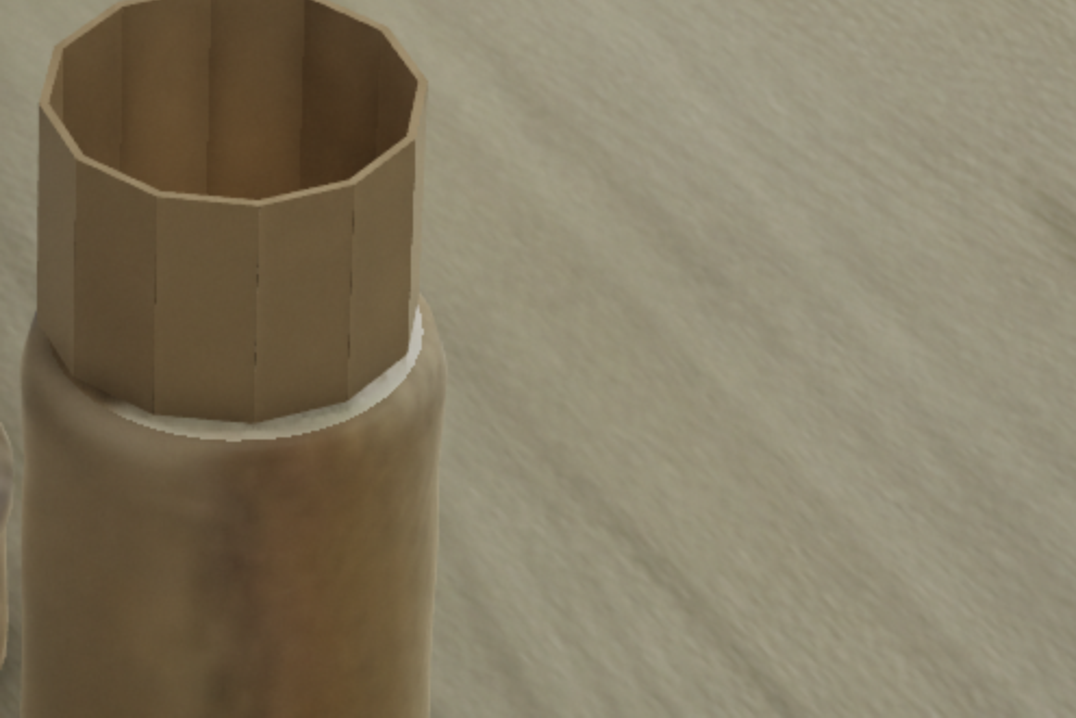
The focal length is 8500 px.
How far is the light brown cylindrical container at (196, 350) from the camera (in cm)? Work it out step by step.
True size ≈ 6.3 cm
Edges: (24, 350), (442, 350)
Apparent size = 442 − 24 = 418 px
Distance from the camera = focal length × true size / apparent size = 8500 × 6.3 / 418 = 128.1 cm
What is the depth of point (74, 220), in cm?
125.5
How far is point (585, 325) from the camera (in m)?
1.576
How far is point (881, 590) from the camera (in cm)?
151.7
